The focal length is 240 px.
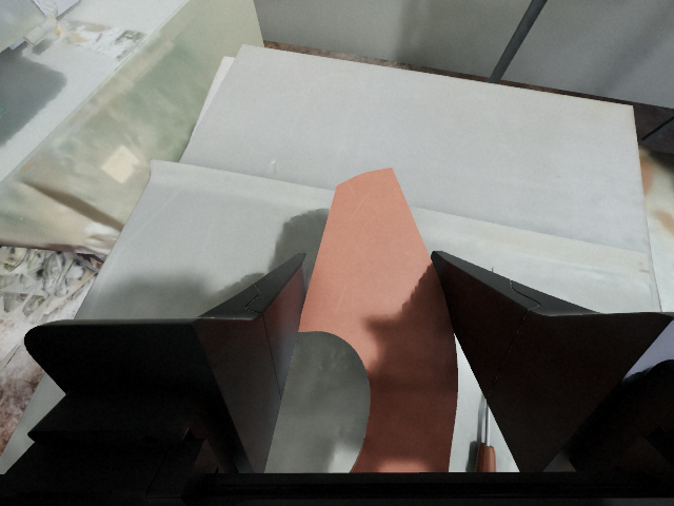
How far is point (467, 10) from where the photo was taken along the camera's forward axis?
0.799m

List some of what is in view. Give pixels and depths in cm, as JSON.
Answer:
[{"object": "scribing awl", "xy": [481, 466], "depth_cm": 12.0}, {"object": "skewed grey plate", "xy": [224, 69], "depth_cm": 23.2}]

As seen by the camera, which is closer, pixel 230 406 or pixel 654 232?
pixel 230 406

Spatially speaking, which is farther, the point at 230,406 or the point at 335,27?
the point at 335,27

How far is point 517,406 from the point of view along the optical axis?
0.065m

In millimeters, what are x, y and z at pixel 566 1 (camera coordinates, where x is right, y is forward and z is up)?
(690, 726, 757)

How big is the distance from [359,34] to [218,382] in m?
1.257

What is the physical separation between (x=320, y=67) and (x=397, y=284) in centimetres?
22.4

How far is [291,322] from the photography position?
3.30 inches

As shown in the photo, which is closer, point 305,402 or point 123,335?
point 123,335

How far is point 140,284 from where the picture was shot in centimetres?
15.9

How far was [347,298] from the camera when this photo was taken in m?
0.098

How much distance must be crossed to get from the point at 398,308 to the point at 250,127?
0.635 feet

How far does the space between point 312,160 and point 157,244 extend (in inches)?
4.99

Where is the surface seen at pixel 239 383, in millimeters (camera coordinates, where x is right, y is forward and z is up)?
(-21, 51, -27)

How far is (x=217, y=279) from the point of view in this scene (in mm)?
159

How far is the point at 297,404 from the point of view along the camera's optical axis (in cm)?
13.6

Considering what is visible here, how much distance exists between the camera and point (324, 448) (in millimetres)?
129
